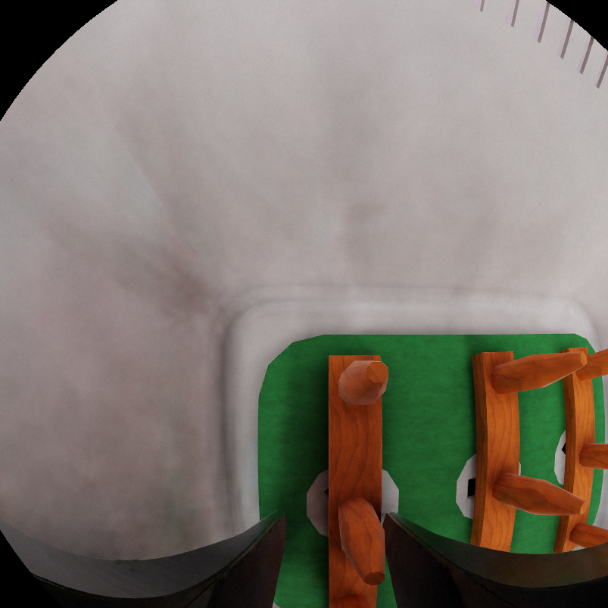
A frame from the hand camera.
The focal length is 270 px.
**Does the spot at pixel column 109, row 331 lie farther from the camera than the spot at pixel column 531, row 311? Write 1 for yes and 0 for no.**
0

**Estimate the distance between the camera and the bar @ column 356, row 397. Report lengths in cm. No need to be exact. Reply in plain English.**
That's 7 cm.

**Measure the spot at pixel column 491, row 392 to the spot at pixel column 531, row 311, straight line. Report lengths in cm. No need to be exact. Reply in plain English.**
Around 8 cm, point to point.

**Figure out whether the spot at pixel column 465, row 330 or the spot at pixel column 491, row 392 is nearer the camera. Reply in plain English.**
It's the spot at pixel column 491, row 392.

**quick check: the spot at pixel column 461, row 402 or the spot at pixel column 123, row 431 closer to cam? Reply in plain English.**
The spot at pixel column 123, row 431 is closest.

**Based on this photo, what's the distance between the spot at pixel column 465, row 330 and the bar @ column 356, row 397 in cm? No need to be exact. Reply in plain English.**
Roughly 10 cm.

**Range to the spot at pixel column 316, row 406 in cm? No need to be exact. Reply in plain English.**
Around 11 cm.

